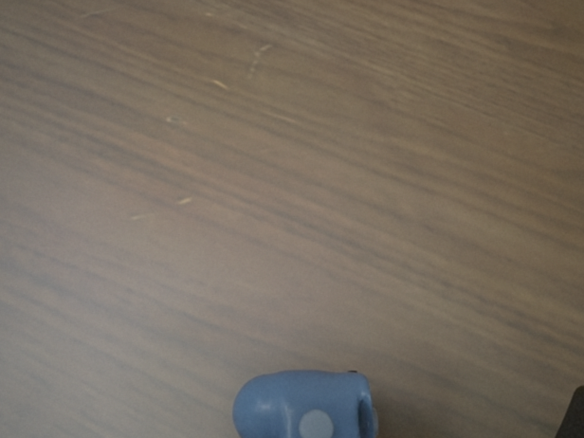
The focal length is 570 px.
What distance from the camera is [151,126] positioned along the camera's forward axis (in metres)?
0.226

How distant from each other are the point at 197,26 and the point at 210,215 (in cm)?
8.8

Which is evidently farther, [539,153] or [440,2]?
[440,2]

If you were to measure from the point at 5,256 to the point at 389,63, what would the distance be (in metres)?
0.168

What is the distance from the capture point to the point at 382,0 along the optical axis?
253 millimetres

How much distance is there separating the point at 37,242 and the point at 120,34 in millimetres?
95

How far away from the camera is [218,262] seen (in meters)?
0.207

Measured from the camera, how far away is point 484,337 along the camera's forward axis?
20.0 centimetres

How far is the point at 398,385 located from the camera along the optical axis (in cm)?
19.3

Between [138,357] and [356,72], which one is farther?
[356,72]

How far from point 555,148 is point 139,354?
177 millimetres

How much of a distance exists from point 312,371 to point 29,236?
130 mm

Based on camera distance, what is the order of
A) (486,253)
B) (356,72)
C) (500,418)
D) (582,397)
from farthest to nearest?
(356,72)
(486,253)
(500,418)
(582,397)

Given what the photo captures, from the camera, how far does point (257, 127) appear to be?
8.96 inches

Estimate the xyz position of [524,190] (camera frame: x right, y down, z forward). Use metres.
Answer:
(0.090, -0.011, 0.221)

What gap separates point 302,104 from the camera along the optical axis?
23.2cm

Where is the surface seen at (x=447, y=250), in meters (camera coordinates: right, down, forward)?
(0.057, 0.012, 0.211)

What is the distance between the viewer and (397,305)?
20.3 centimetres

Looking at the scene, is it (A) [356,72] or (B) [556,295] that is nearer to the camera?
(B) [556,295]

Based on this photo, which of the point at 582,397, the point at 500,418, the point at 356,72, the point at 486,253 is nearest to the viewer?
the point at 582,397

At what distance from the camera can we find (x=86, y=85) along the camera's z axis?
232 mm

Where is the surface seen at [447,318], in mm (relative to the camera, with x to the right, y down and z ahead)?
(55, 35, 202)

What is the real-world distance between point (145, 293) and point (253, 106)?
0.085 m
